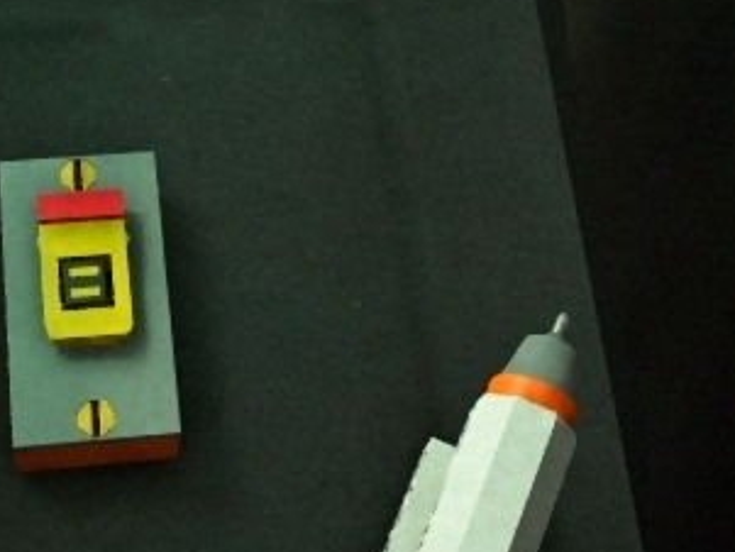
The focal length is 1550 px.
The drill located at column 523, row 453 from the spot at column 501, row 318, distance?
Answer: About 17.3 cm.
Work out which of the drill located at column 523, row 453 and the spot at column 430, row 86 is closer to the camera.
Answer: That's the drill located at column 523, row 453.
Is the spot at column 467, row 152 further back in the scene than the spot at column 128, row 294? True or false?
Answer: true
